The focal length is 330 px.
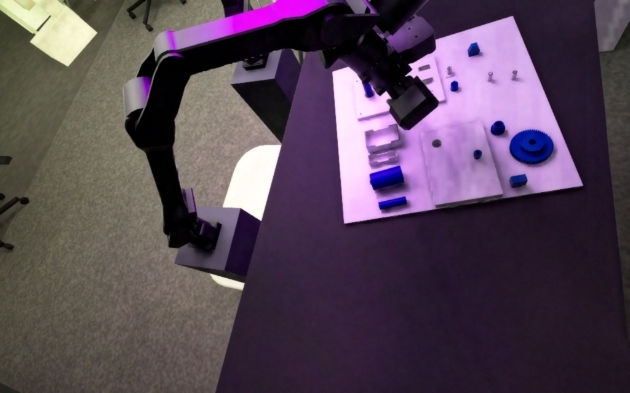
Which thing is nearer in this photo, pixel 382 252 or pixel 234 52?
pixel 234 52

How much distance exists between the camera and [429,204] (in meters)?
0.585

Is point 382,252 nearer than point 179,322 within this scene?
Yes

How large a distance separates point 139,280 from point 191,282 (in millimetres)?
362

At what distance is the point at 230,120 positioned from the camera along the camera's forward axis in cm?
210.9

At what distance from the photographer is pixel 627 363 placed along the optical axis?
423 mm

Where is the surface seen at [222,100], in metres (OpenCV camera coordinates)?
(-0.617, -0.642, 2.212)

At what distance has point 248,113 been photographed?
2074 millimetres

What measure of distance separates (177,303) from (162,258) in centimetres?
29.3

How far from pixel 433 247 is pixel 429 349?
0.160 metres

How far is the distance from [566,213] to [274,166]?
1.112 meters

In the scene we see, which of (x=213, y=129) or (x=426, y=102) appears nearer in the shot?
(x=426, y=102)

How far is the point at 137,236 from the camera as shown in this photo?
79.40 inches

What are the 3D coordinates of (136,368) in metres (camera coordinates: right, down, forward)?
(-0.898, 0.867, 1.667)

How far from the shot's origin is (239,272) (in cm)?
74.4

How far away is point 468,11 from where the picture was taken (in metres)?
0.719

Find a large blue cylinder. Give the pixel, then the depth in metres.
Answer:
(397, 177), 0.595 metres

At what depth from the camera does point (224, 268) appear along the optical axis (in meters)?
0.698
